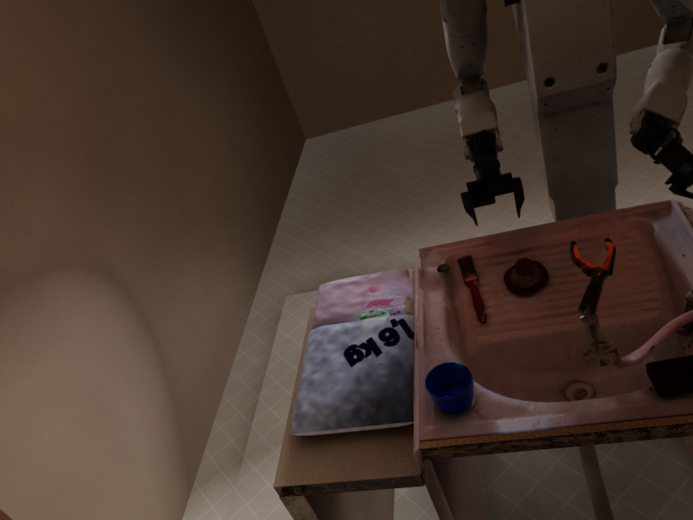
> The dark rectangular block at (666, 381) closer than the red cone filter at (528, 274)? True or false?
True.
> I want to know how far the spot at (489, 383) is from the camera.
1.48 m.
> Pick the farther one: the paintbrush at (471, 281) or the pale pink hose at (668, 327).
The paintbrush.
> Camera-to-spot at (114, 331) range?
2.09 m.
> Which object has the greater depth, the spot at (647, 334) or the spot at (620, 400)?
The spot at (647, 334).
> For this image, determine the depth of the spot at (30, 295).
1.75 m.
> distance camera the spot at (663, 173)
3.03 m.
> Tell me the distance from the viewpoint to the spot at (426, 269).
1.62 m.
